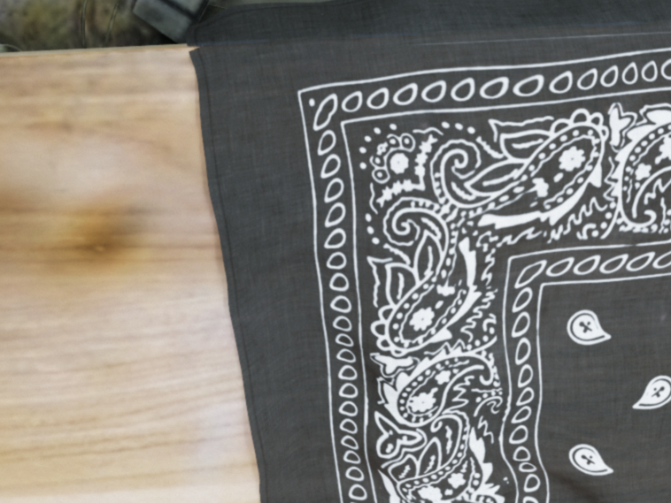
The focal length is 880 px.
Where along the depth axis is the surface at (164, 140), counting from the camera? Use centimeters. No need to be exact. I'd say 40 cm.
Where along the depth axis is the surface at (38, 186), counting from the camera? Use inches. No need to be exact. Around 16 in.
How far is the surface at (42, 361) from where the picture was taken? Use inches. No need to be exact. Depth: 17 in.
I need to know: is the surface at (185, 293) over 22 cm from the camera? Yes
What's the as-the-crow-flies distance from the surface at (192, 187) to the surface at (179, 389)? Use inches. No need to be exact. approx 4 in
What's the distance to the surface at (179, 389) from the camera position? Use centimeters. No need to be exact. I'd say 43 cm.
